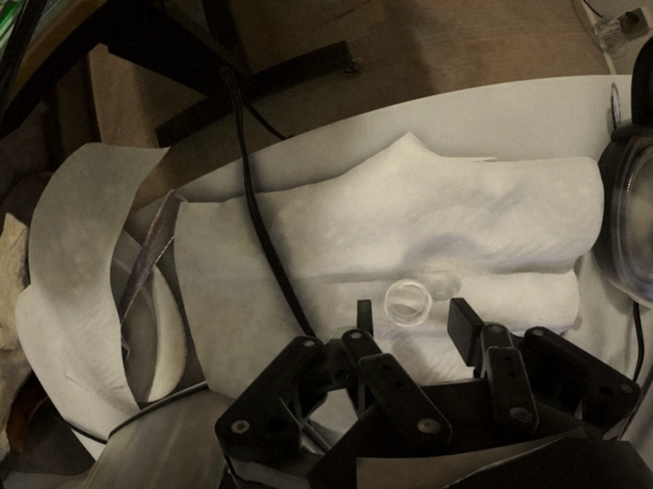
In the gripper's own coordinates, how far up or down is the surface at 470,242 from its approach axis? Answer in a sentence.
For the arm to point straight at the surface at 470,242, its up/down shift in the gripper's frame is 3.7 cm up.
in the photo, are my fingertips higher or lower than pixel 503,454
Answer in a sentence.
The fingertips are higher in the photo.
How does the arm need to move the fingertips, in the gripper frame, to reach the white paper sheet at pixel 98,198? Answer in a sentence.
It's 23.0 cm left, 7.4 cm up and 4.1 cm forward.
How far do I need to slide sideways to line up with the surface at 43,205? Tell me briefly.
31.7 cm left.
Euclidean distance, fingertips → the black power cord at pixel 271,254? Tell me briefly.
approx 9.2 cm
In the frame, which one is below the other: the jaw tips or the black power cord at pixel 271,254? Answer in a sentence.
The jaw tips appear below the black power cord at pixel 271,254 in the frame.
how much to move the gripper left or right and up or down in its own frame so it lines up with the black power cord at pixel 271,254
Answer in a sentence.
To line the gripper up with the black power cord at pixel 271,254 in its own frame, it should move 8.2 cm left and 2.6 cm up.
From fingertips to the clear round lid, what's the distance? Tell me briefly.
Something like 2.9 cm.
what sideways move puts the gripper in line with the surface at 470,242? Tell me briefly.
Estimate: 3.7 cm right.
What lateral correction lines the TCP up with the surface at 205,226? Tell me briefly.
Close to 12.5 cm left.
